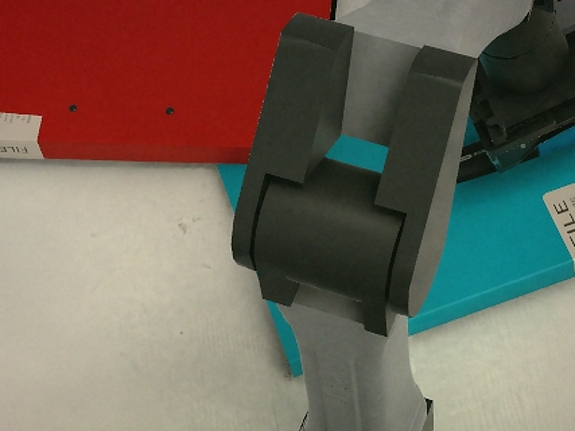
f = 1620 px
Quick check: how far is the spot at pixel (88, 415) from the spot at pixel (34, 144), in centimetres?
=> 21.5 cm
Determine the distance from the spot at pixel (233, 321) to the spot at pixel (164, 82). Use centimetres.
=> 19.7 cm
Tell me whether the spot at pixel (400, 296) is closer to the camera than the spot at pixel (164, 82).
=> yes
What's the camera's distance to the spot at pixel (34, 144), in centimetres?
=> 123.0 cm
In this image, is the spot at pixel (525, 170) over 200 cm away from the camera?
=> no
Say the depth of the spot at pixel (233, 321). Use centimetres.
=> 117.6 cm
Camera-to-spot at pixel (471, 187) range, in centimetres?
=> 118.2 cm
